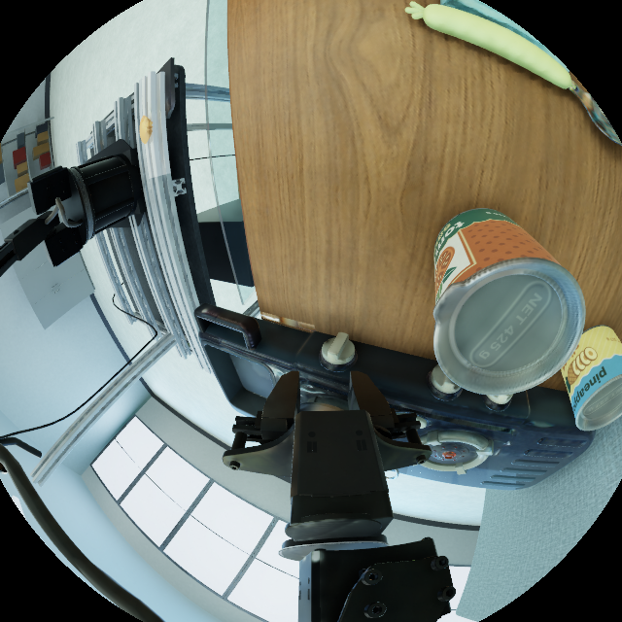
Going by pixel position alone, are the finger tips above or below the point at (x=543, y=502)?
above
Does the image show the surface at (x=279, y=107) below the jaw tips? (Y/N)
N
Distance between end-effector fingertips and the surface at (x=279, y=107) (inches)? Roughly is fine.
8 in
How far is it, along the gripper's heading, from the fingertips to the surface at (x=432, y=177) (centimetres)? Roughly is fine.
1 cm
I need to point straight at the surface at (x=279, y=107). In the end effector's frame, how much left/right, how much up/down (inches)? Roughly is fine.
left by 1 in; up by 7 in
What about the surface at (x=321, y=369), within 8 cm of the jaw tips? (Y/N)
Y
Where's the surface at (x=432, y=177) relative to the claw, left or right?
right
